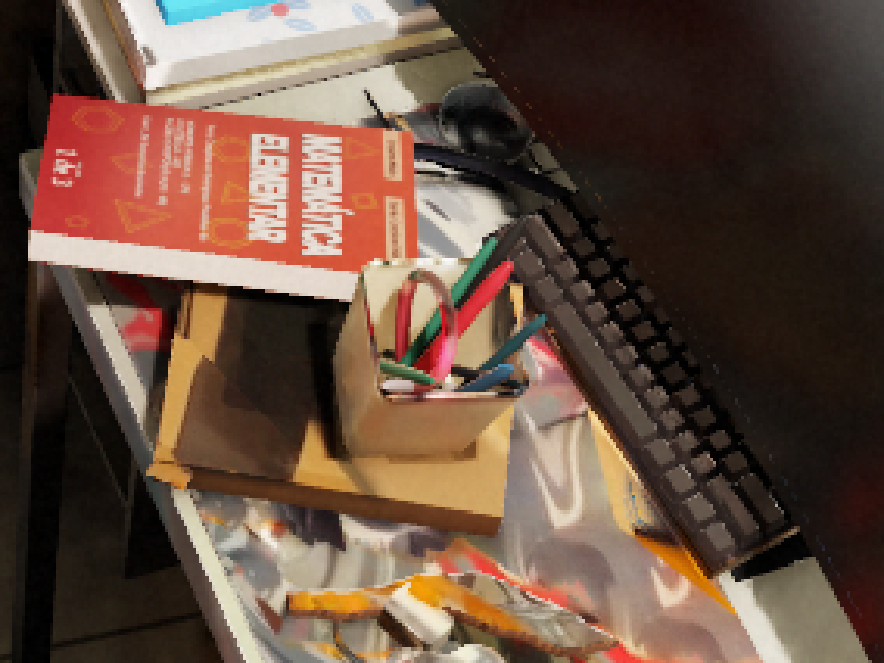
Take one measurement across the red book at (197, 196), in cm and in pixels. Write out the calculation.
True span ≈ 24.7 cm
Edge pixels: (37, 180), (417, 220)
Span in pixels = sqrt((417 - 37)^2 + (220 - 180)^2) = 382 px
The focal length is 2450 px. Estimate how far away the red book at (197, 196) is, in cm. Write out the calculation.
Distance from the camera = focal length * true span / span in pixels = 2450 * 24.7 / 382 = 158.4 cm
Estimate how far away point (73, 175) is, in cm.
158.7
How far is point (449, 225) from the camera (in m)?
1.685
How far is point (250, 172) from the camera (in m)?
1.624
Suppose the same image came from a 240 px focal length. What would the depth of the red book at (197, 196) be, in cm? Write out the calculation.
Distance from the camera = focal length * true span / span in pixels = 240 * 24.7 / 382 = 15.5 cm
